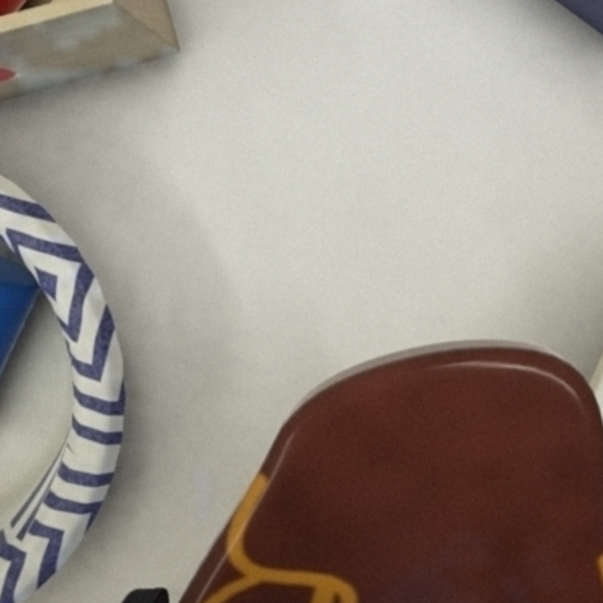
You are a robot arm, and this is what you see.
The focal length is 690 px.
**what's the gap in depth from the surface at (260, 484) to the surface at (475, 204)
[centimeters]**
11.2

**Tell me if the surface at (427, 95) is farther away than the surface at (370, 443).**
Yes.

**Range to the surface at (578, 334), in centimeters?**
22.7

